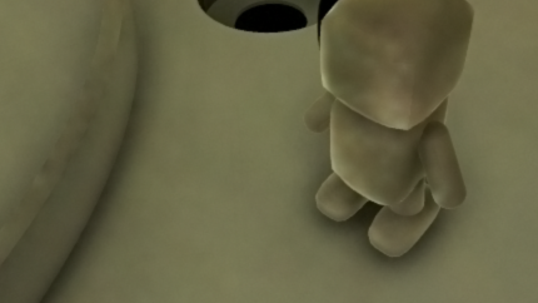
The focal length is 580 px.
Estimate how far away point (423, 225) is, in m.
0.153
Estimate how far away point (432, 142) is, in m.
0.130
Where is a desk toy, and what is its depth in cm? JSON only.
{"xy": [384, 128], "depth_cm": 12.7}
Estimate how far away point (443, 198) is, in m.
0.134
